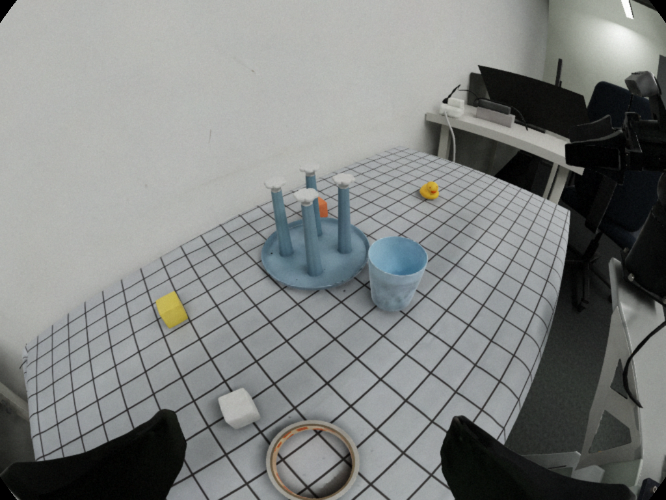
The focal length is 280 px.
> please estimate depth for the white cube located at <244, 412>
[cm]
23.8 cm.
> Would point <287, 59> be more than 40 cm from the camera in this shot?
Yep.
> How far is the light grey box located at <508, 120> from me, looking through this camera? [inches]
31.9 in.
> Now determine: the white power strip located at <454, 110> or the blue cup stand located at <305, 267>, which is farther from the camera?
The white power strip.
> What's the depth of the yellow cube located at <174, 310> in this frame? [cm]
34.1 cm.
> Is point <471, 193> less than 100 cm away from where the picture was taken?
Yep.
